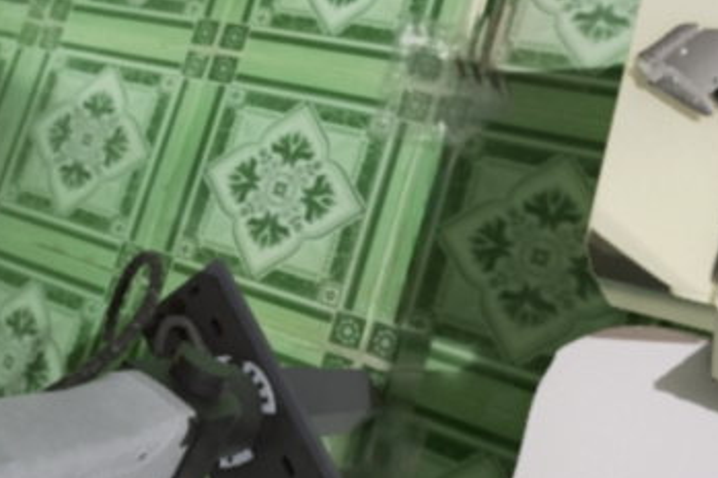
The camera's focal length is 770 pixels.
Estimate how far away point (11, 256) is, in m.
1.029
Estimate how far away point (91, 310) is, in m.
0.956
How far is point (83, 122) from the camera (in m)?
1.040
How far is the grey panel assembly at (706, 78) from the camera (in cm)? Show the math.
Actual size ≈ 6.2 cm
Opposite edges: (702, 114), (712, 28)
Size in pixels = √((712 − 702)² + (114 − 28)²) = 87 px
Depth = focal length × actual size ÷ size in pixels = 770 × 6.2 ÷ 87 = 54.9 cm
